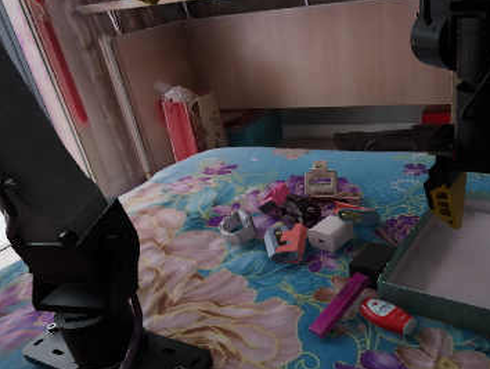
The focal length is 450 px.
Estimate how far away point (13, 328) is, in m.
0.51
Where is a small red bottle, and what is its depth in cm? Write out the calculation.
Position in the image: (381, 310)
Edges: (360, 305), (414, 327)
Span in pixels = sqrt((414 - 360)^2 + (327 - 305)^2) = 58 px
Real span ≈ 5.8 cm
Depth = focal length * real span / span in pixels = 450 * 5.8 / 58 = 45.0 cm
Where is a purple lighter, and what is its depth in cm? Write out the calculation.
Position in the image: (341, 304)
Edges: (314, 335), (364, 275)
Span in pixels = sqrt((364 - 314)^2 + (335 - 275)^2) = 78 px
Real span ≈ 8.1 cm
Depth = focal length * real span / span in pixels = 450 * 8.1 / 78 = 46.7 cm
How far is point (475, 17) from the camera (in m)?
0.34
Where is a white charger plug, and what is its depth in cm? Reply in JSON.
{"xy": [331, 229], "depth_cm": 57.0}
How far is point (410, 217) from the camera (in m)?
0.63
